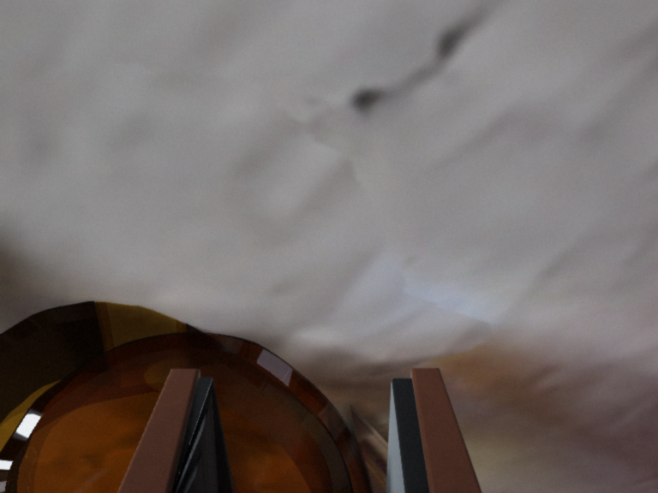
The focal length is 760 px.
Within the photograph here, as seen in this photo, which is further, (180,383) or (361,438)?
(361,438)

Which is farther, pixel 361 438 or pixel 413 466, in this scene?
pixel 361 438

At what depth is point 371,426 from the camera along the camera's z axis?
0.192m

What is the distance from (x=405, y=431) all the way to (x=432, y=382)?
0.035ft

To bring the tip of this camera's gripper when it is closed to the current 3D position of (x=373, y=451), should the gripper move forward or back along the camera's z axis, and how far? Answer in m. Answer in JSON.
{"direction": "forward", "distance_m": 0.081}

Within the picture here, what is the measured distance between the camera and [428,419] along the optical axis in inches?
4.03

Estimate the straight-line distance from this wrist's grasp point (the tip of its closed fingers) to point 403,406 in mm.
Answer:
20

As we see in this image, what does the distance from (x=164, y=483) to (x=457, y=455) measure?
0.120 ft

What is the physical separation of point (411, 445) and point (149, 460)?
0.111ft

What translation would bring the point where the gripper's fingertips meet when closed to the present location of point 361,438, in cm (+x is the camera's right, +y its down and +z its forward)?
(1.2, 1.9, 7.5)

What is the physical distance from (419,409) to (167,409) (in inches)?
1.37

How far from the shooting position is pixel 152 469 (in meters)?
0.094

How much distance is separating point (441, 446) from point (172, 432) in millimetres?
35

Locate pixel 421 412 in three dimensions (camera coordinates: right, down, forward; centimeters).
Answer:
(1.3, 2.3, 10.4)

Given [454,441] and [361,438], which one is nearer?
[454,441]

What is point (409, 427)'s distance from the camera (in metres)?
0.102

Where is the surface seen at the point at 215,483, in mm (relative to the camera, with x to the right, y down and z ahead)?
(-17, 36, 114)

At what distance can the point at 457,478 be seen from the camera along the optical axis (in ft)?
0.305

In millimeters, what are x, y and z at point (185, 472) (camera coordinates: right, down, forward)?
(-18, 28, 95)

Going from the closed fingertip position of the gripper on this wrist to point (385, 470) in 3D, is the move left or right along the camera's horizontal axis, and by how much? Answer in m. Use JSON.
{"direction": "right", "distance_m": 0.019}

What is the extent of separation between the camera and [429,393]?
0.107m

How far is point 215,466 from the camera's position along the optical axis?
0.114 m

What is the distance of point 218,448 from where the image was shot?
11.5 centimetres

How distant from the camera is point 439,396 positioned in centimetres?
10.7
